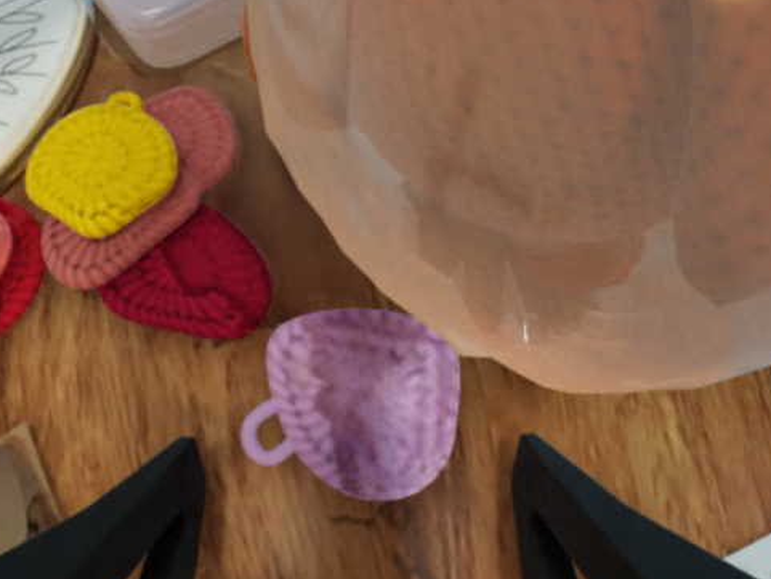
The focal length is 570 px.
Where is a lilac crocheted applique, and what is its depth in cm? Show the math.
Location: (391, 377)
Edge pixels: (266, 369), (455, 429)
Apparent size = sqrt((455 - 266)^2 + (429 - 369)^2) = 198 px
Real size ≈ 4.5 cm
Distance = focal length * real size / apparent size = 570 * 4.5 / 198 = 13.0 cm
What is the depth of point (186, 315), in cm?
13.8
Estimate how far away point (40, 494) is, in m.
0.125
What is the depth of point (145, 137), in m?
0.145
